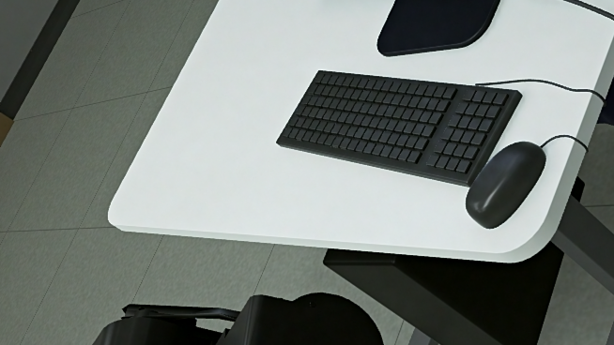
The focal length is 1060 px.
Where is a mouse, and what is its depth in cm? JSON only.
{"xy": [518, 181], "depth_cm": 118.9}
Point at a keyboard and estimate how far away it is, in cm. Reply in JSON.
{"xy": [330, 112], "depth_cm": 153.9}
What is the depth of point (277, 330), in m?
0.514
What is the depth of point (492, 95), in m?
1.307
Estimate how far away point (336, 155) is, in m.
1.480
